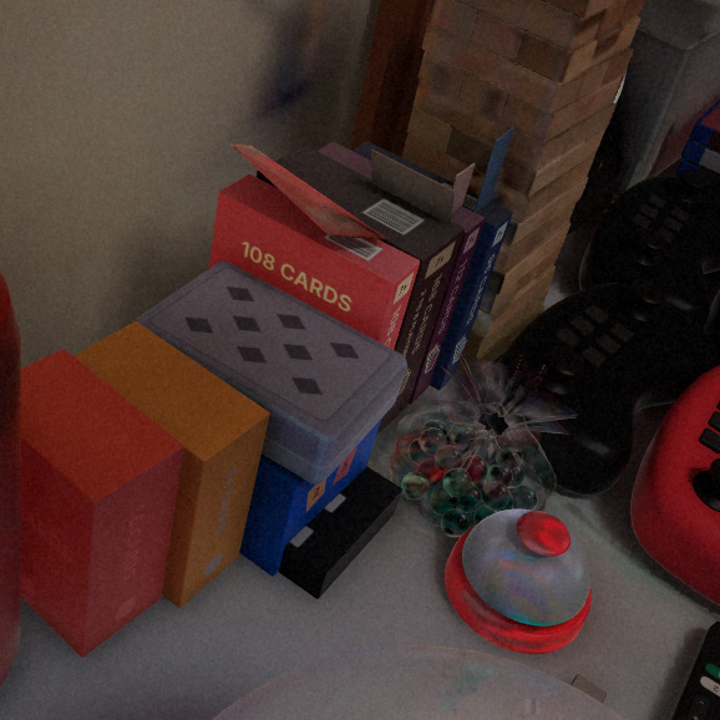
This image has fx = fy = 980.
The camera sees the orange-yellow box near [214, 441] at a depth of 35 cm.
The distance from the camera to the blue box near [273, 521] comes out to 40 cm.
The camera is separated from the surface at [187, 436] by 35 cm.
